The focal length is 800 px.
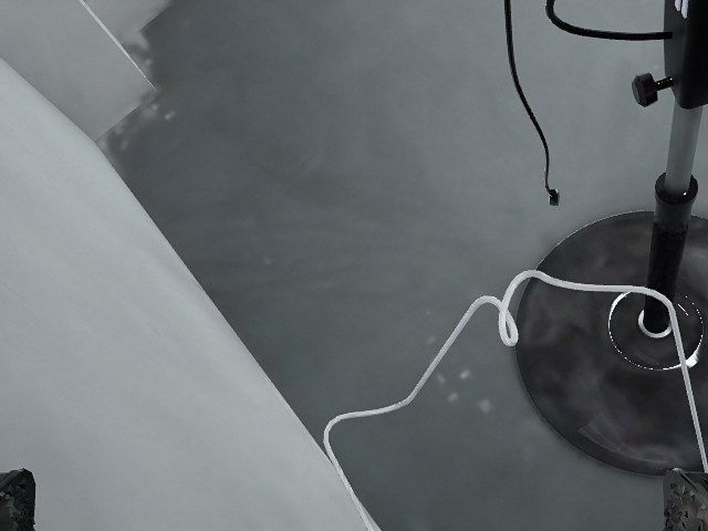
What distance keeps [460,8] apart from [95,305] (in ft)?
3.27

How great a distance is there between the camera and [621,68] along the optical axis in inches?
52.47

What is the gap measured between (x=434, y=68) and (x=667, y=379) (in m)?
0.69

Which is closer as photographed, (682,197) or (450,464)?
(682,197)

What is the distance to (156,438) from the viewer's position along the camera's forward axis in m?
0.62

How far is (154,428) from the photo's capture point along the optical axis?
63.4cm

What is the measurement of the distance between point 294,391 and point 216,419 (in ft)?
1.51

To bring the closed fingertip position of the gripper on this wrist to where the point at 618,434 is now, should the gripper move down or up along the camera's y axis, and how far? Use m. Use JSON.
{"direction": "down", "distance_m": 0.212}

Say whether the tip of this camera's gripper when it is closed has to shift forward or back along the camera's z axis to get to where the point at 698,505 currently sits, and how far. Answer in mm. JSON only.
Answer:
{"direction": "back", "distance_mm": 31}

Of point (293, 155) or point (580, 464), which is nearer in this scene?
point (580, 464)

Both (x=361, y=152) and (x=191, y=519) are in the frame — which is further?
(x=361, y=152)

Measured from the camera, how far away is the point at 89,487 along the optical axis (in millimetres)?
470

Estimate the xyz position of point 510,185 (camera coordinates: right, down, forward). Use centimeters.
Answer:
(25.8, -13.2, 130.6)

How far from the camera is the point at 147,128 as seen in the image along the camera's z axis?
5.181 feet

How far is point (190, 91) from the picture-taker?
5.204 feet

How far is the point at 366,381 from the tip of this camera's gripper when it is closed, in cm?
112.8

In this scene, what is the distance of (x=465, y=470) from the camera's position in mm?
1148

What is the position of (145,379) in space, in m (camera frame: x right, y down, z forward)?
(-0.183, 0.101, 0.708)

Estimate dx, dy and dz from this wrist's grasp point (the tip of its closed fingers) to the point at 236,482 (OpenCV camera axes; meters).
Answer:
(-0.105, 0.173, 0.584)

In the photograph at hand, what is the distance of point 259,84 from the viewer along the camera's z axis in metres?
1.54

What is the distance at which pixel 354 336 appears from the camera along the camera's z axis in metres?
1.28

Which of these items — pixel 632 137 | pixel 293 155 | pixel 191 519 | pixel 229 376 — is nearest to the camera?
pixel 191 519

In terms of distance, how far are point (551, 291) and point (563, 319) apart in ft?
0.17

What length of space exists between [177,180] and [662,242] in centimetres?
95.3

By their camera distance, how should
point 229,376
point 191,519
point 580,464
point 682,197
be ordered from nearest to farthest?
point 191,519, point 682,197, point 229,376, point 580,464

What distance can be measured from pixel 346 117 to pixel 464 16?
29.0 centimetres

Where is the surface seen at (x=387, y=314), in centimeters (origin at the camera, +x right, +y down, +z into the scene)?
(5.4, 7.9, 127.8)
